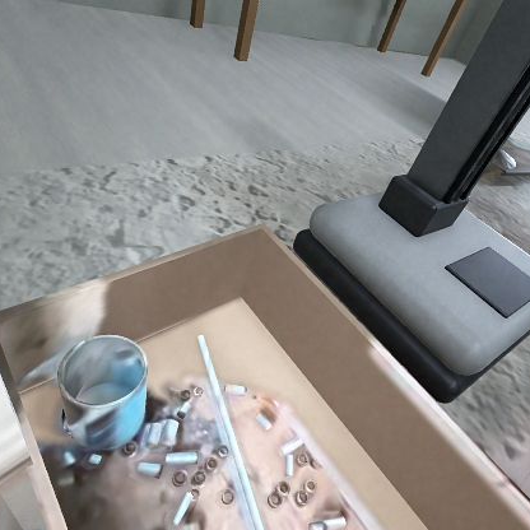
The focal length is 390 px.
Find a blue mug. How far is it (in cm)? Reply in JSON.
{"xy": [98, 370], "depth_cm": 59.9}
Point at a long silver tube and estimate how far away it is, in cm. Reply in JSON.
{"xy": [223, 412], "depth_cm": 64.2}
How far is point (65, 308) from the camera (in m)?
0.535
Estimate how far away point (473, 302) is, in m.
0.739
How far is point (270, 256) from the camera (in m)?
0.734
